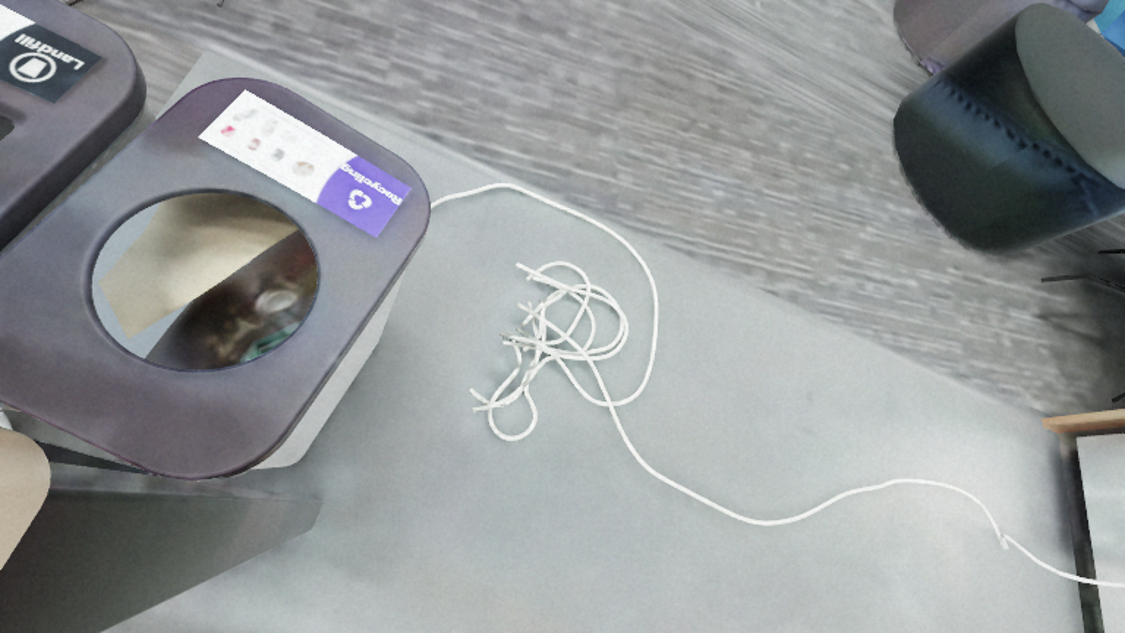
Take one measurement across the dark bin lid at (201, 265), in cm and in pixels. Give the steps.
Real span: about 39.9 cm
Endpoints: (82, 440), (312, 103)
Apparent span = sqrt((312 - 82)^2 + (440 - 103)^2) = 408 px
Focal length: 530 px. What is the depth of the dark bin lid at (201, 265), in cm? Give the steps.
Distance from the camera = focal length * real span / apparent span = 530 * 39.9 / 408 = 51.8 cm
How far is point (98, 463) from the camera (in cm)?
61.2
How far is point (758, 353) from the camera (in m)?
1.395
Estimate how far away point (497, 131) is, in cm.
133.7
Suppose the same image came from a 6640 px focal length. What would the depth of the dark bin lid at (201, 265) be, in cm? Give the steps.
Distance from the camera = focal length * real span / apparent span = 6640 * 39.9 / 408 = 649.4 cm
